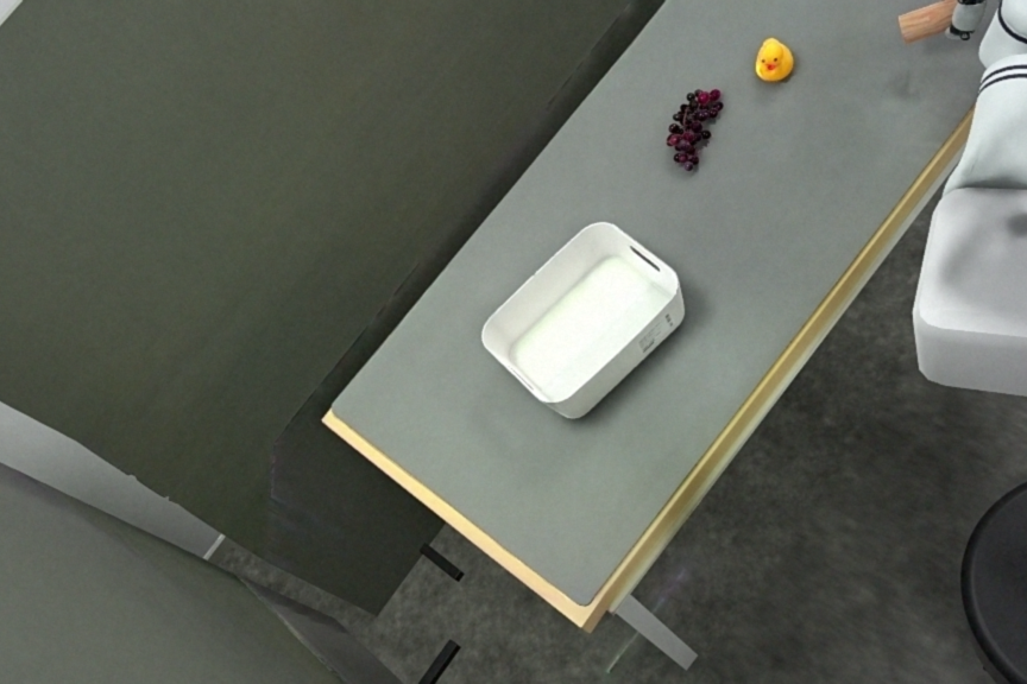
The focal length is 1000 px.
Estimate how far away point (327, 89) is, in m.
1.68
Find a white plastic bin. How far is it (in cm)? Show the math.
Pixel: (540, 340)
Opposite edges: (521, 383), (652, 252)
Apparent size = √((652 − 521)² + (383 − 252)²) = 185 px
Physical size ≈ 29.4 cm
Distance = focal length × physical size / apparent size = 1000 × 29.4 / 185 = 158.9 cm
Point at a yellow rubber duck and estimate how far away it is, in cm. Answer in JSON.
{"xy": [775, 67], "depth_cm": 170.5}
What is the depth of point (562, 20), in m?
2.02
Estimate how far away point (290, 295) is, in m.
1.81
